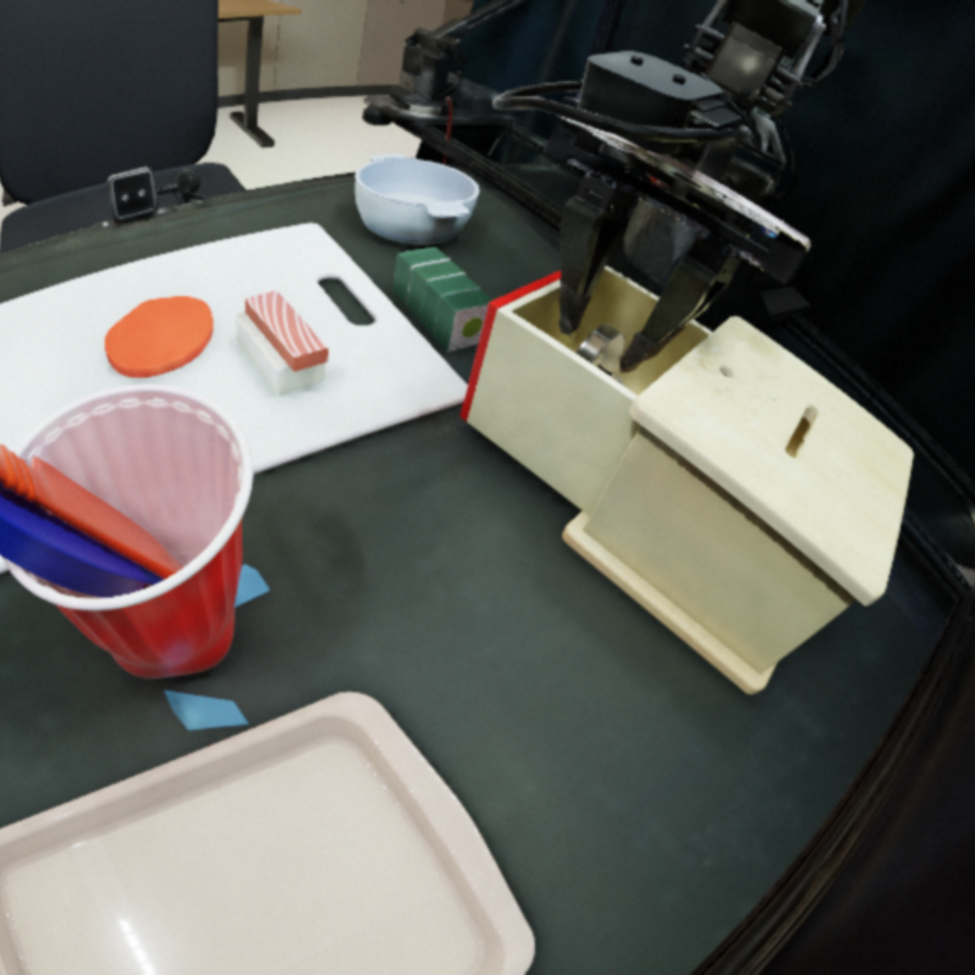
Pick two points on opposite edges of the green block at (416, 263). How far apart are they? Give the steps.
Actual size ≈ 4.8 cm
Edges: (392, 288), (433, 247)
Size in pixels = √((433 - 392)² + (288 - 247)²) = 58 px
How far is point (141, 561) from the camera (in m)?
0.216
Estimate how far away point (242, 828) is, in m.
0.210
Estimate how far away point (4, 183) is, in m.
0.725
